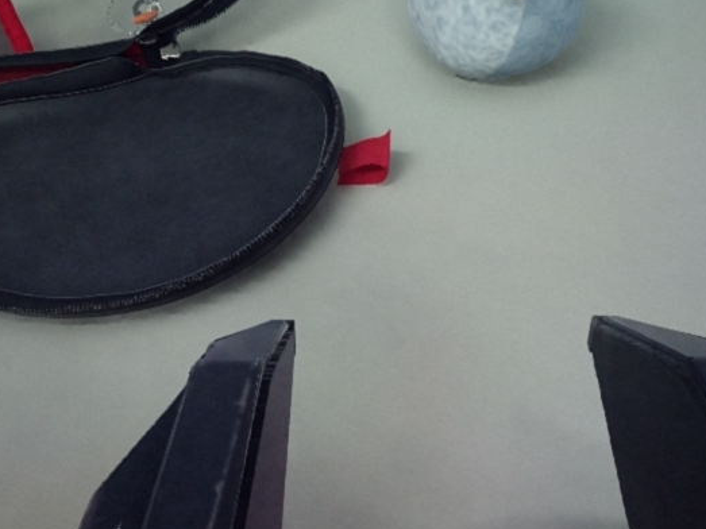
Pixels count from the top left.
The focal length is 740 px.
how much further back is the point at [130, 147] compared to the point at [238, 213]
(in cm) Leave out the unit.
4.8
What's the distance from my viewpoint to the point at [546, 325], in cm? Leave out the unit.
24.4
Is the distance from the camera to the point at [223, 521] smaller than the distance from the camera to the point at [92, 259]? True or false?
true
How far is the point at [622, 429] from where the picture was taken, in cm? Leave out the unit.
9.6
What's the camera depth reading for the point at [234, 286], in cm? Leave out the unit.
27.7
What is the Euclidean distance between the point at [234, 286] and the point at [546, 325], in cm? Leave out the unit.
11.3
